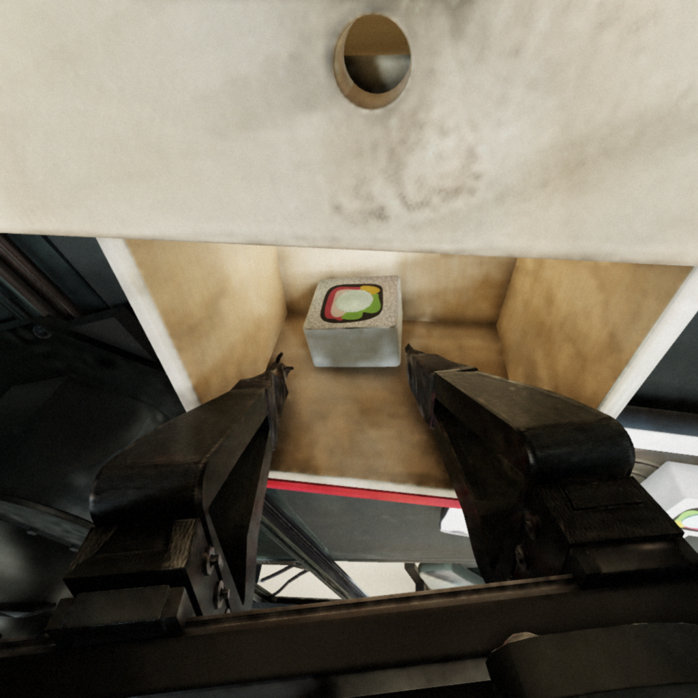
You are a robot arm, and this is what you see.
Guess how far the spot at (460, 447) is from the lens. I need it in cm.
11.7 centimetres or so.
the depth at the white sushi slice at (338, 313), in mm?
The white sushi slice at (338, 313) sits about 156 millimetres away.
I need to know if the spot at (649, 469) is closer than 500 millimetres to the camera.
Yep.
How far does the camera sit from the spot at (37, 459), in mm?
203 millimetres from the camera.
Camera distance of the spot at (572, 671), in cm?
4.0 centimetres from the camera.
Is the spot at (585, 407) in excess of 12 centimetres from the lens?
Nope.
